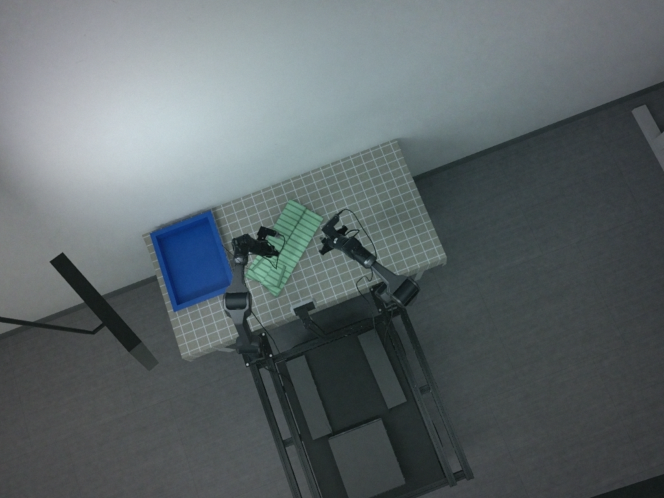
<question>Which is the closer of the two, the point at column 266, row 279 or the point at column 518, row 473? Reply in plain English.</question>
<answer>Comparing how far the point at column 266, row 279 and the point at column 518, row 473 are from the camera, the nearer is the point at column 266, row 279.</answer>
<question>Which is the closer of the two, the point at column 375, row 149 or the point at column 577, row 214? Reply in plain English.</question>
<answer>Comparing how far the point at column 375, row 149 and the point at column 577, row 214 are from the camera, the nearer is the point at column 375, row 149.</answer>
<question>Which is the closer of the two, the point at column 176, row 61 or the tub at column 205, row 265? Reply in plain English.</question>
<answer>Comparing how far the point at column 176, row 61 and the tub at column 205, row 265 are from the camera, the nearer is the point at column 176, row 61.</answer>
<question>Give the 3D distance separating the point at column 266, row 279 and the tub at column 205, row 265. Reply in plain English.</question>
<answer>A straight line from the point at column 266, row 279 to the tub at column 205, row 265 would be 1ft long.</answer>
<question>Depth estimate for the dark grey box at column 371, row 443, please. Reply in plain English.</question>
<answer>Relative to the camera, the dark grey box at column 371, row 443 sits at a depth of 8ft.</answer>
